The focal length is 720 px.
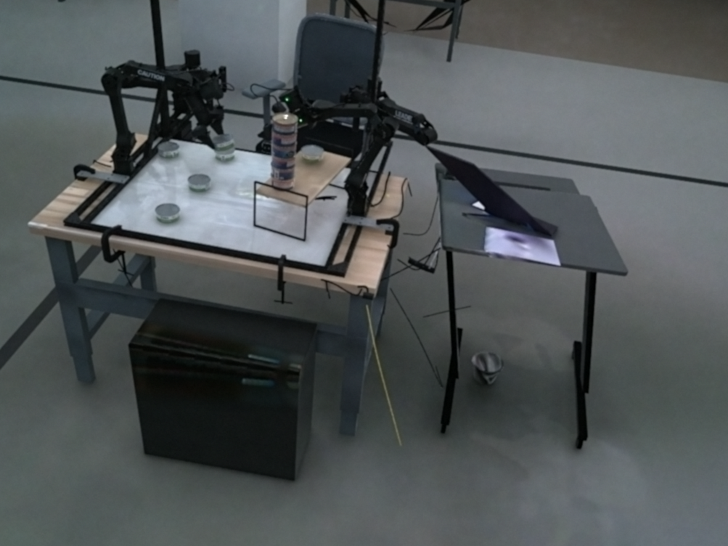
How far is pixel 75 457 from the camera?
2670 millimetres

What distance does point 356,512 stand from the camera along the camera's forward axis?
258.6 centimetres

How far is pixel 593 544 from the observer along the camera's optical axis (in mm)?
2561

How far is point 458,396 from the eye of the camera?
3093 millimetres

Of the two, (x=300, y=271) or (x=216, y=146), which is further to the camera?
(x=216, y=146)

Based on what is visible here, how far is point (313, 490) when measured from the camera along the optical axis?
2.644 m

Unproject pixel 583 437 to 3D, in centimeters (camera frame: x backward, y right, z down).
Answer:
(-285.8, 87.2, 65.4)

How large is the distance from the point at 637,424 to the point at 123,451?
2.099 metres

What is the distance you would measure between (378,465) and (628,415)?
44.63 inches

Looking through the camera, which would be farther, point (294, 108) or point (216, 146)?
point (216, 146)

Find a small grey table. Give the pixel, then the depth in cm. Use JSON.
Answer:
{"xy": [583, 237], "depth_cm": 243.3}

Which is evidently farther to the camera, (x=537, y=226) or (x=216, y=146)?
(x=216, y=146)

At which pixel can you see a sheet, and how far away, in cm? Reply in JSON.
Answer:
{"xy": [547, 254], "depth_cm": 232.8}

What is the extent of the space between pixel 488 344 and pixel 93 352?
1.775 meters

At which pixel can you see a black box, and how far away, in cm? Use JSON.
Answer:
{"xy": [258, 420], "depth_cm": 249.9}

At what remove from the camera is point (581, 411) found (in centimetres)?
295.6

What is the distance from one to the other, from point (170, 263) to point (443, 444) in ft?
5.566

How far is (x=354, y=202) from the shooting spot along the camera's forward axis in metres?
2.612

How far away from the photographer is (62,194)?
263.5 centimetres

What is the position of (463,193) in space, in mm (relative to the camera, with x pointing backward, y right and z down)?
(-2604, 360, -288)
